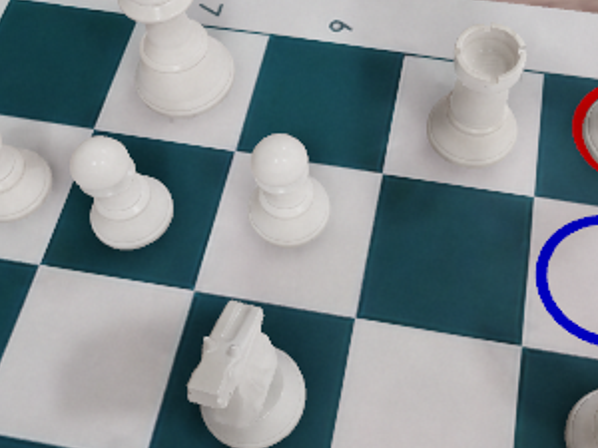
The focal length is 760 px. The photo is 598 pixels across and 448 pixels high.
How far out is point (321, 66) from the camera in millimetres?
206

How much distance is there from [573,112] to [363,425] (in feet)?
0.318

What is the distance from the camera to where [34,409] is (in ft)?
0.568

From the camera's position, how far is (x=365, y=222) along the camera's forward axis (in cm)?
18.5

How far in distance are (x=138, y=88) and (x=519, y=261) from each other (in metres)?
0.108

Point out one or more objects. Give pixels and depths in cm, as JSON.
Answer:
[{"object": "white rook", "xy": [481, 120], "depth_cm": 17.7}]

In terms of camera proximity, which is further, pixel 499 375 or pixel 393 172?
pixel 393 172

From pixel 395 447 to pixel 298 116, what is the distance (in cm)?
8.7

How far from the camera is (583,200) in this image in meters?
0.183

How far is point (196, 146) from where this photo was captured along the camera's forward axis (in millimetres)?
198

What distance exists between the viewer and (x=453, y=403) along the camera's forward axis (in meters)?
0.165

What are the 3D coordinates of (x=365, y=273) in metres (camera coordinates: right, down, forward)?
(0.016, 0.012, 0.180)

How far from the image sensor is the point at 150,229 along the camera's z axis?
0.606ft

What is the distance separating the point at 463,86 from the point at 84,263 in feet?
0.324

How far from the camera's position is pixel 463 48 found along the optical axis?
0.168m

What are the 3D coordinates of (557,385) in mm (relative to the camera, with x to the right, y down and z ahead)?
(57, 35, 165)
